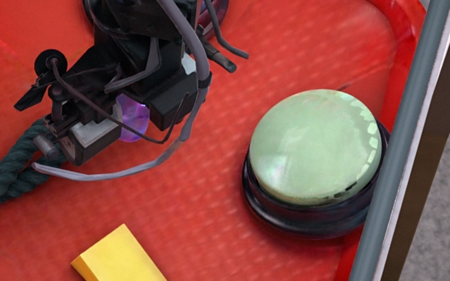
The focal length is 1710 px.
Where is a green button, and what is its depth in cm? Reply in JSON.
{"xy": [305, 196], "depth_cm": 92.1}
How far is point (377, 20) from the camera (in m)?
1.034
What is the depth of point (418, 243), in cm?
180.0
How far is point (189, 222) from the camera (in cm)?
95.8
